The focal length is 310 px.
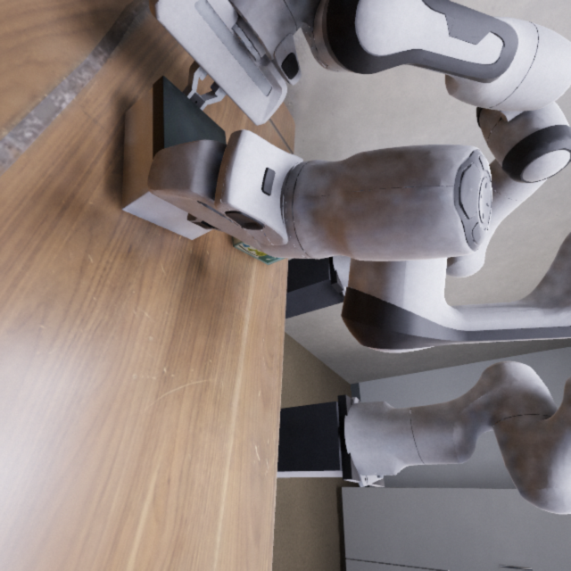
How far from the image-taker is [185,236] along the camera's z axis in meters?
0.446

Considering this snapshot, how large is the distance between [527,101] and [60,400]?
0.711 meters

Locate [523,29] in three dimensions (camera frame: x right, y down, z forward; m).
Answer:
(0.318, -0.342, 0.411)

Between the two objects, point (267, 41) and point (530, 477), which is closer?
point (267, 41)

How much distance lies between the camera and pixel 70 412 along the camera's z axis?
26.3cm

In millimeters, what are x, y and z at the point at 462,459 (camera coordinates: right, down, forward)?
(335, 330, 580)

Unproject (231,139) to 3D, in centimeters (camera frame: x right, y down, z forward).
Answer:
(-4.1, -11.2, 23.6)

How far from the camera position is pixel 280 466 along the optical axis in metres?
0.713

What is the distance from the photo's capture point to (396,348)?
0.961ft

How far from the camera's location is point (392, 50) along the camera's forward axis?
340mm

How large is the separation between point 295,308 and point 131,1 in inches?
33.11

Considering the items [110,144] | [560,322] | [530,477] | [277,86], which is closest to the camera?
[560,322]

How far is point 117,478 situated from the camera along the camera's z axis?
279 mm

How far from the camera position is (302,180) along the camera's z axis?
0.246m

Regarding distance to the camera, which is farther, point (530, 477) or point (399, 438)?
point (399, 438)

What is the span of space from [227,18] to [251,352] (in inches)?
17.73

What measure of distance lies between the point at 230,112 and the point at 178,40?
13.45 inches

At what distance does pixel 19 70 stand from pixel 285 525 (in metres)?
2.147

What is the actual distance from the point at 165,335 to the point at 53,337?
116 millimetres

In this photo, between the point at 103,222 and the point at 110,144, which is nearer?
the point at 103,222

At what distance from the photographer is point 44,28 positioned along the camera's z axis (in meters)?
0.352

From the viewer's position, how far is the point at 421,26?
0.335m

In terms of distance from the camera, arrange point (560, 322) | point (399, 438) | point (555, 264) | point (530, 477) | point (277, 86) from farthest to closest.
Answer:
1. point (399, 438)
2. point (530, 477)
3. point (277, 86)
4. point (555, 264)
5. point (560, 322)
